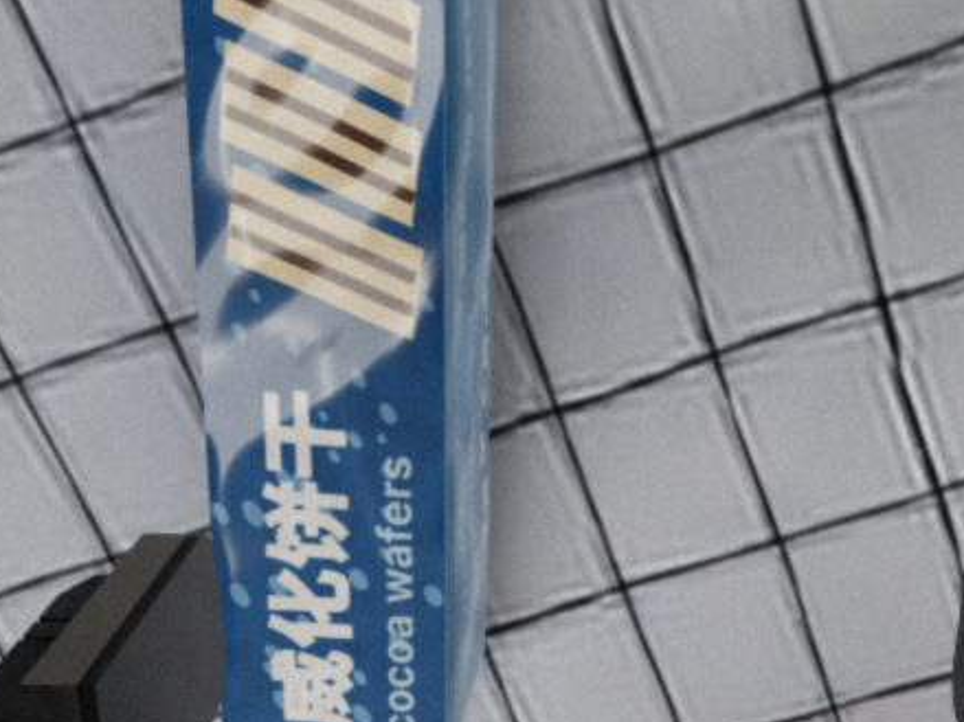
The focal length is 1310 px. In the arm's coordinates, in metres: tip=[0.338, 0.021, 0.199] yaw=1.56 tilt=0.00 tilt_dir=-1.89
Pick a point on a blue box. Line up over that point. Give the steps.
Blue box: at (370, 189)
Spot straight below the gripper: (592, 305)
Error right in the picture ≈ -0.040 m
Error up in the picture ≈ 0.034 m
Picture right, in the arm's axes = (cos(yaw), sin(yaw)) = (cos(1.56), sin(1.56)) = (0.011, 1.000)
Picture up, in the arm's axes = (-sin(yaw), cos(yaw)) = (-1.000, 0.011)
Move = error right * picture right + error up * picture up = -0.040 * (0.011, 1.000) + 0.034 * (-1.000, 0.011) = (-0.034, -0.040) m
New position = tip + move = (0.338, 0.021) + (-0.034, -0.040) = (0.304, -0.019) m
Length of the move = sqrt((-0.034)^2 + (-0.040)^2) = 0.052 m
Already lined up (within 0.02 m)? 0.052 >= 0.02, so no
